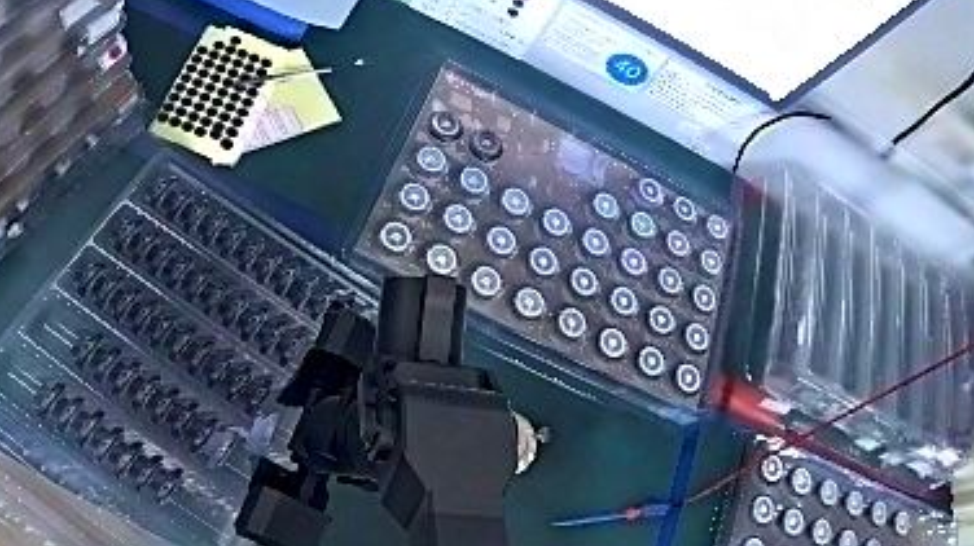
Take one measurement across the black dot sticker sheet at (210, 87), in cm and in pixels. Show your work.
Actual size ≈ 9.9 cm
Edge pixels: (181, 73), (261, 113)
Size in pixels = √((261 - 181)² + (113 - 73)²) = 89 px
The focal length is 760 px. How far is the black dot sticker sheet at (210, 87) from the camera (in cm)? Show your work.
Distance = focal length · actual size / size in pixels = 760 · 9.9 / 89 = 84.5 cm
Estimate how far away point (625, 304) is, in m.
0.745
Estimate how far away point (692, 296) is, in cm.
77.3
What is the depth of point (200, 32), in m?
0.827
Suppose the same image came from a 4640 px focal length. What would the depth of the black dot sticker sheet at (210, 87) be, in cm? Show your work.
Distance = focal length · actual size / size in pixels = 4640 · 9.9 / 89 = 516.1 cm
